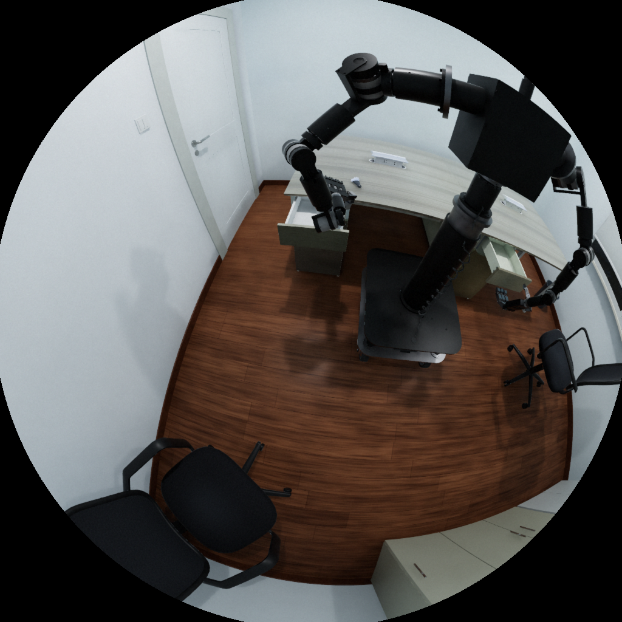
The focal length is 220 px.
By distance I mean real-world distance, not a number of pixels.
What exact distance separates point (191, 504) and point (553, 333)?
2.424 metres

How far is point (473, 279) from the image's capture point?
52.20 inches

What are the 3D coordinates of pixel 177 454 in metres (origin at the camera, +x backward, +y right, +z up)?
(-1.044, -0.882, -0.947)

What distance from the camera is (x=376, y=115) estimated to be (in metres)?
1.400

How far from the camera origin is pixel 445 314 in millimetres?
1055

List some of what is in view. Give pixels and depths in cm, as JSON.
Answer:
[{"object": "desk drawer", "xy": [509, 262], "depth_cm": 99.5}]

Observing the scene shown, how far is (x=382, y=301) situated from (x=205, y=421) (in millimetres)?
1293

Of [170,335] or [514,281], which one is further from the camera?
[170,335]

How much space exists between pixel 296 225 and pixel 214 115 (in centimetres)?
120.8

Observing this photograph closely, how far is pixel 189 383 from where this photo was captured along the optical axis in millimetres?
1280

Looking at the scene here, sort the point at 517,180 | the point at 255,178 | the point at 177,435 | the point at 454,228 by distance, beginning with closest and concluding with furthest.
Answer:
the point at 517,180
the point at 454,228
the point at 177,435
the point at 255,178

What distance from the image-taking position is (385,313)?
3.486 ft

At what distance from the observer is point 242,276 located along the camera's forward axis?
66.28 inches

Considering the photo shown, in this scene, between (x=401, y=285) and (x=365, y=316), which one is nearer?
(x=365, y=316)

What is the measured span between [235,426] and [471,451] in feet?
5.280

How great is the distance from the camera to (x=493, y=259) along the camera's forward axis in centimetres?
94.1

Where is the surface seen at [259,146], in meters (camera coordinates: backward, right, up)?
(-1.874, -0.567, 1.799)

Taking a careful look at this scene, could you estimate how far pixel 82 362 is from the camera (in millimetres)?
548
